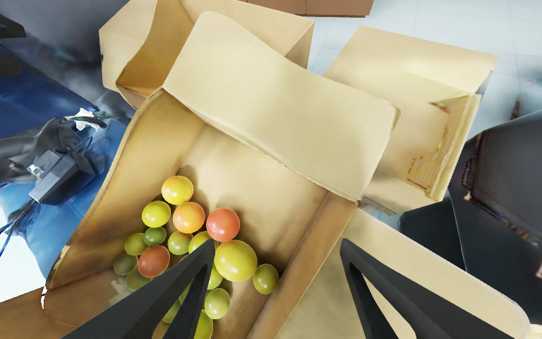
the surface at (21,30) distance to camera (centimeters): 24.1
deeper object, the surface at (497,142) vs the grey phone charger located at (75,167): grey phone charger located at (75,167)
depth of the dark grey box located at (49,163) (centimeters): 50.6
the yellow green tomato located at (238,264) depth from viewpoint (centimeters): 23.6
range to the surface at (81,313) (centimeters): 23.8
